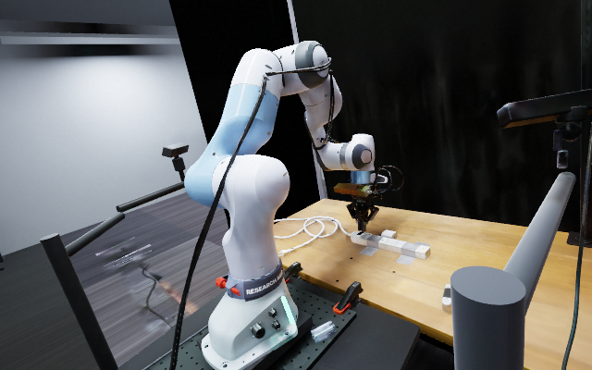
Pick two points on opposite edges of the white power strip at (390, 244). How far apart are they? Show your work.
Actual span ~ 7.9 cm
Edges: (378, 242), (401, 247)
Apparent span = sqrt((401 - 378)**2 + (247 - 242)**2) = 24 px
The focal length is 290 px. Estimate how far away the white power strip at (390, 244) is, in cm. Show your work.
Distance from the camera = focal length * actual span / apparent span = 290 * 7.9 / 24 = 95.5 cm
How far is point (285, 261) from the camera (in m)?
1.052
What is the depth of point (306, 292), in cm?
80.8
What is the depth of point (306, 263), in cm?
101.2
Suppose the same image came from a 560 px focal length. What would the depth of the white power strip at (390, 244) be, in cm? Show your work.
Distance from the camera = focal length * actual span / apparent span = 560 * 7.9 / 24 = 184.3 cm
